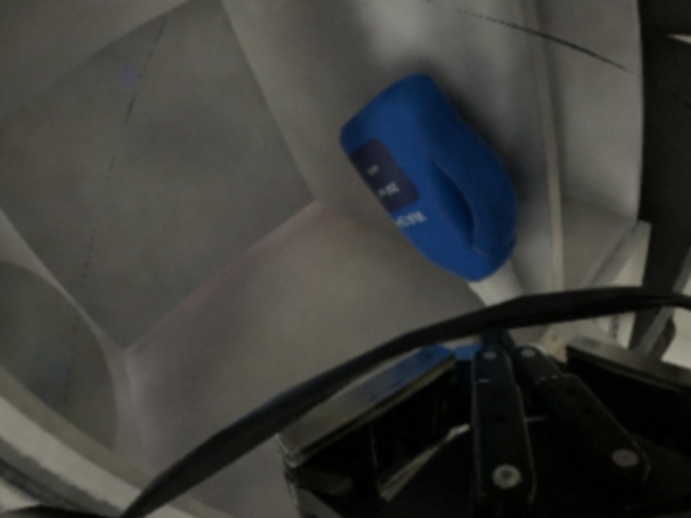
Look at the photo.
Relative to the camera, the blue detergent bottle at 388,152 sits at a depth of 17 centimeters.
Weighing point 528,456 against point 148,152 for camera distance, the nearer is point 528,456.
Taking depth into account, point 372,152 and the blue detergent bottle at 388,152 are 1 centimeter apart.
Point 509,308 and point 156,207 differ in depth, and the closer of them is point 509,308.
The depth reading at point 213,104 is 33 centimeters.
